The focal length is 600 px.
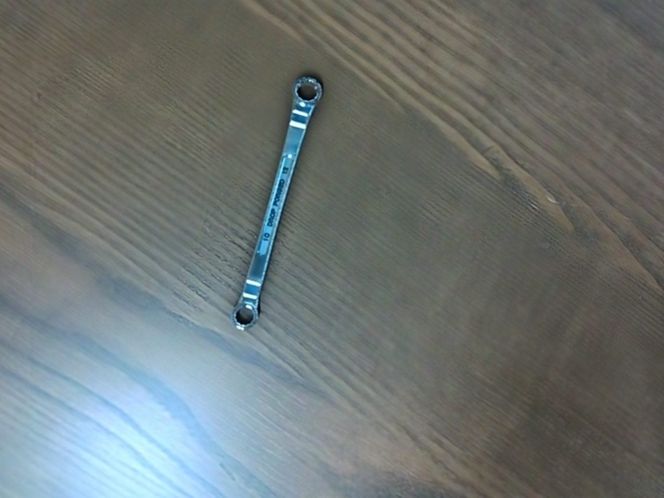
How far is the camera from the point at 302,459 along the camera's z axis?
0.38 m

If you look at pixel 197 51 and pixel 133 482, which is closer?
pixel 133 482

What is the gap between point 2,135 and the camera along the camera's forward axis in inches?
14.79

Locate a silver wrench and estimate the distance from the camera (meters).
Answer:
(281,181), 0.383 meters

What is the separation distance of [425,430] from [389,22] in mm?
270

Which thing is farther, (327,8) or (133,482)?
(327,8)

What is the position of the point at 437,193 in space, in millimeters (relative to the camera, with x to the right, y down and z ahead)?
(70, -37, 400)

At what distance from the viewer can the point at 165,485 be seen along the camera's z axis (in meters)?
0.37

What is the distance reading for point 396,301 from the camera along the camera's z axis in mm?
392

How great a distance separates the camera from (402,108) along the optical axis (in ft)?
1.32

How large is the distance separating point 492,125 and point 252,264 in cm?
18.6

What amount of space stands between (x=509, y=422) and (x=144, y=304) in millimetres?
245

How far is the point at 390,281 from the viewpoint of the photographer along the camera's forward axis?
0.39 metres

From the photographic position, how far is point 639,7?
42.7 centimetres

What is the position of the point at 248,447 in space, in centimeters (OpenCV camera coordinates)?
(-5.2, 12.3, 37.5)

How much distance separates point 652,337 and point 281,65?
30.7 cm

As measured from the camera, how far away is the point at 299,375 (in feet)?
1.25
